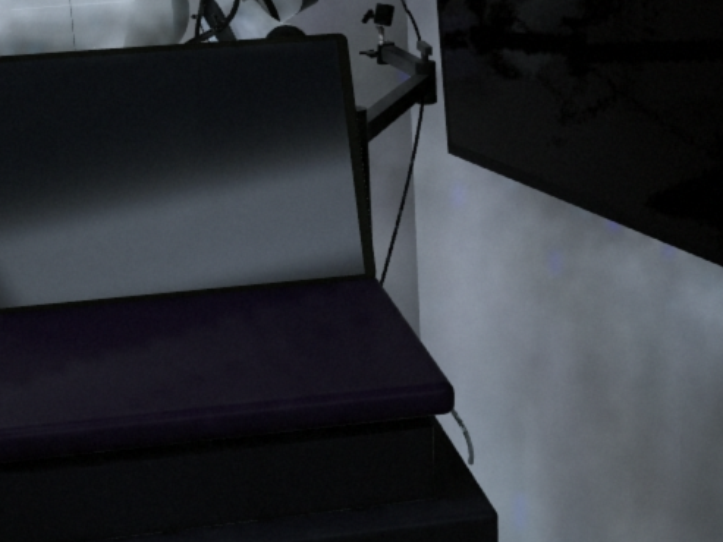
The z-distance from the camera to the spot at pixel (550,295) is 209 centimeters.
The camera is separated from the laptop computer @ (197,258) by 125 centimeters.
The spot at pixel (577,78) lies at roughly 166 centimeters from the camera.
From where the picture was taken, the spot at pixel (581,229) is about 197 centimeters away.
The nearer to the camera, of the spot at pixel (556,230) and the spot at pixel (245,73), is the spot at pixel (245,73).
